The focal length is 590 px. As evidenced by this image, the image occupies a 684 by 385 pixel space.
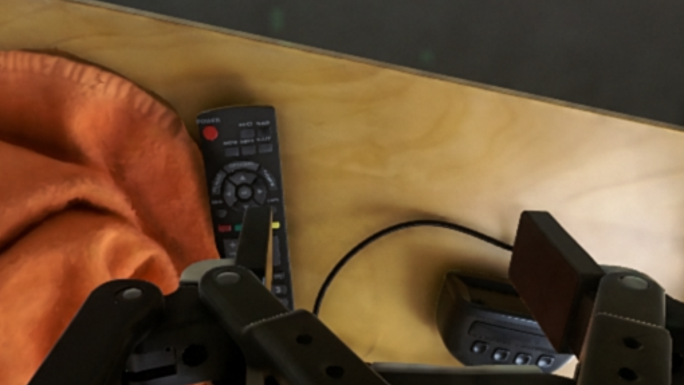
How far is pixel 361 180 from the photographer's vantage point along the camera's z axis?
0.393 m

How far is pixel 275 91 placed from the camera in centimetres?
37.0

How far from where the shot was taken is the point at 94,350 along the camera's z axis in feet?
0.301

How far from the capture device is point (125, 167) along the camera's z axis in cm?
36.7

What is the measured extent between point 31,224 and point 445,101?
253 millimetres

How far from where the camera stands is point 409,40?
590 mm

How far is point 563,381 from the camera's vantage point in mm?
98

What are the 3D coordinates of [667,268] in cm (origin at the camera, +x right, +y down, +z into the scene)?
(22.2, 5.5, 42.9)

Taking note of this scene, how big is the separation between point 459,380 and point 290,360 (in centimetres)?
2.9

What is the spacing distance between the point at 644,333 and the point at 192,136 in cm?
31.8

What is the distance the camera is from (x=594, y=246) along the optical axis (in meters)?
0.420

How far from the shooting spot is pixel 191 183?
14.64 inches

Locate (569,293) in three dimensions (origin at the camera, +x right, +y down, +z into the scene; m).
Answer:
(0.050, 0.023, 0.136)

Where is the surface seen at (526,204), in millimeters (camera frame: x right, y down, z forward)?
(120, 10, 406)

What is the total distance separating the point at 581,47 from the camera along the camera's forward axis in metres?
0.603
